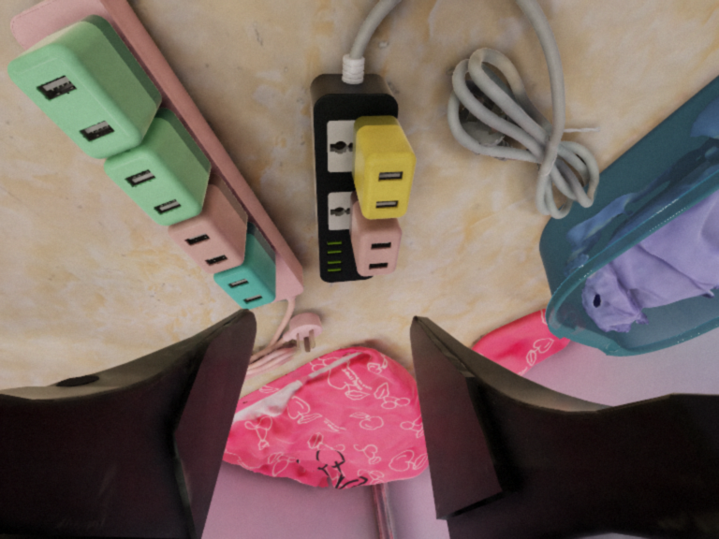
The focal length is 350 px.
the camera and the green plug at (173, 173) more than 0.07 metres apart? Yes
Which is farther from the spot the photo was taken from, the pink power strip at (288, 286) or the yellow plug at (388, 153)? The pink power strip
